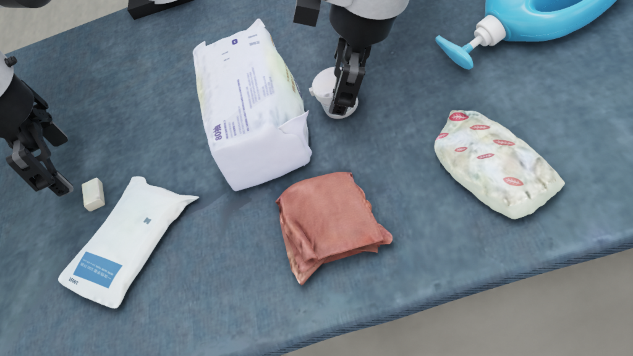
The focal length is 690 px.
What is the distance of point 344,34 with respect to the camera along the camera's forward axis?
776 mm

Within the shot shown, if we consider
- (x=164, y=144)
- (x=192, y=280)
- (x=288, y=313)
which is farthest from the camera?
(x=164, y=144)

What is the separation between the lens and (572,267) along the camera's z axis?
4.852 ft

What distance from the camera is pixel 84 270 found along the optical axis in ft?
2.859

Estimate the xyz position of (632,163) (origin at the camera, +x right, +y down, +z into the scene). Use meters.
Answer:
(0.342, -0.016, 0.750)

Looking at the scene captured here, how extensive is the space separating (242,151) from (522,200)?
1.064ft

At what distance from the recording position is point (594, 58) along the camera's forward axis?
0.845 metres

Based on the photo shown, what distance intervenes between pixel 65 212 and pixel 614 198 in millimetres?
713

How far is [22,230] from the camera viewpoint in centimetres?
98.4

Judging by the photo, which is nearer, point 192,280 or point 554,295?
point 192,280

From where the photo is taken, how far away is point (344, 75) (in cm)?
78.1

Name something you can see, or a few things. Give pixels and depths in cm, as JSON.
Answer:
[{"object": "white packet", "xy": [140, 202], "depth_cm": 90.3}, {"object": "folded cloth", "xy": [332, 227], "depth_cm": 78.3}, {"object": "small block", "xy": [91, 186], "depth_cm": 96.7}, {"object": "large plastic pack", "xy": [256, 120], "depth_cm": 82.2}]

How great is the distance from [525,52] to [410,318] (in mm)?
800

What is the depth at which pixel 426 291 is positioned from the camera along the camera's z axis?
0.741m

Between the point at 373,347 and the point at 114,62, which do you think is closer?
the point at 114,62

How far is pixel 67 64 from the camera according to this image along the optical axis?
117.8 cm

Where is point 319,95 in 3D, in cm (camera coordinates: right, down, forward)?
(0.4, -10.5, 88.3)

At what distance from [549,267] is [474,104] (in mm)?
232
